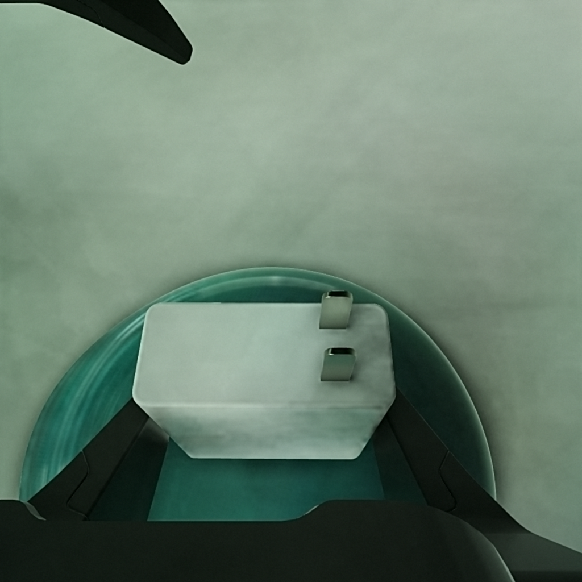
Operator: How far from the white charger at [265, 398] is point [252, 209]? In m, please.
Robot: About 0.165 meters.
Operator: How far from point [184, 246] is point [411, 235]? In m, please.
Robot: About 0.117 meters.
Operator: How far from point [550, 295] is point [382, 389]? In m, please.
Robot: About 0.166 meters.
Operator: How far from point [229, 143] is point [335, 309]? In m, please.
Robot: About 0.202 meters.
Operator: closer to camera: point [382, 389] or point [550, 295]?
Robot: I'd say point [382, 389].
Operator: Which is the far one, point [411, 235] or the white charger at [265, 398]?
Robot: point [411, 235]
Operator: Is point [335, 309] more than 0.075 meters from where the picture was taken?
Robot: yes
Operator: Checking: how far is point [229, 143] from my camera right now? In m, please.
Robot: 0.278 meters.
